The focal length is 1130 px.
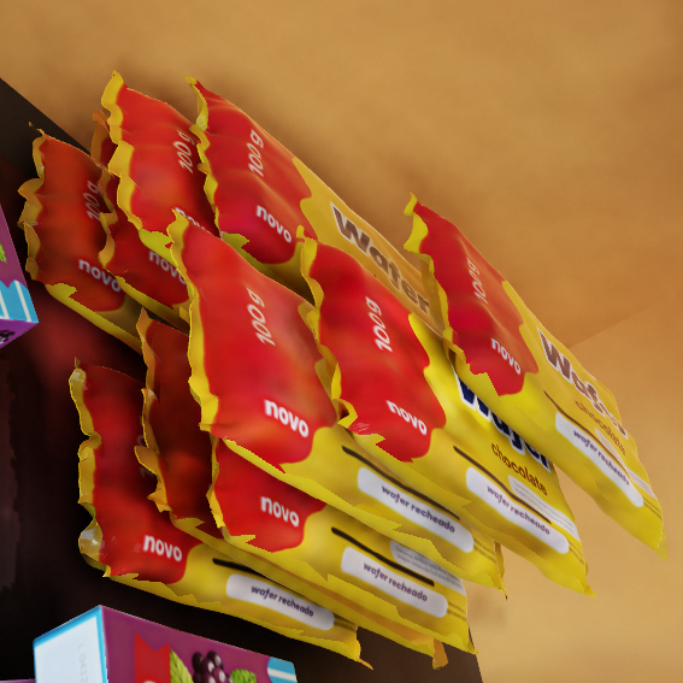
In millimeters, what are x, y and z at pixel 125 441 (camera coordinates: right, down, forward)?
(-76, 36, 396)

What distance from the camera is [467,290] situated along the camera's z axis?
0.452m

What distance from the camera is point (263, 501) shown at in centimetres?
36.7

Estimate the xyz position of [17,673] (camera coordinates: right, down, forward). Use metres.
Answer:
(-0.095, 0.097, 0.327)

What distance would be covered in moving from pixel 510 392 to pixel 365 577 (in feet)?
0.307

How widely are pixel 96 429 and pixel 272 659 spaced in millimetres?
105

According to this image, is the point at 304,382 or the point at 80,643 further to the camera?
the point at 304,382

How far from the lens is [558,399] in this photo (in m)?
0.480

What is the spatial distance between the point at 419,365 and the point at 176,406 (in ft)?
0.297

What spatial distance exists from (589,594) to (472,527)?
8.8 cm

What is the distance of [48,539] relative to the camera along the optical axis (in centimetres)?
36.6

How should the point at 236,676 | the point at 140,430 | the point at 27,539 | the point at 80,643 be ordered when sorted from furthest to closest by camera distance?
the point at 140,430 > the point at 27,539 > the point at 236,676 > the point at 80,643

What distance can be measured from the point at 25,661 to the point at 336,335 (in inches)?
5.73

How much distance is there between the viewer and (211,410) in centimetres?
33.3

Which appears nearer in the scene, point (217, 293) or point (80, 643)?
point (80, 643)

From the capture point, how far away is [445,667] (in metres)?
0.581

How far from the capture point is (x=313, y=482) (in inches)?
14.68

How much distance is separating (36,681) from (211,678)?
50 mm

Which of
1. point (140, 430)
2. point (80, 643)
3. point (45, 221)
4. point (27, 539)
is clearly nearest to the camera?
point (80, 643)

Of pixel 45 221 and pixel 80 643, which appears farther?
pixel 45 221

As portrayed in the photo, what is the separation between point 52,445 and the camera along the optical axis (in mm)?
391

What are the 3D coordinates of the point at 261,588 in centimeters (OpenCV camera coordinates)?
(-3.0, 9.2, 42.2)

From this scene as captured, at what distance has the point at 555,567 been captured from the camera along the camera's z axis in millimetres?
474
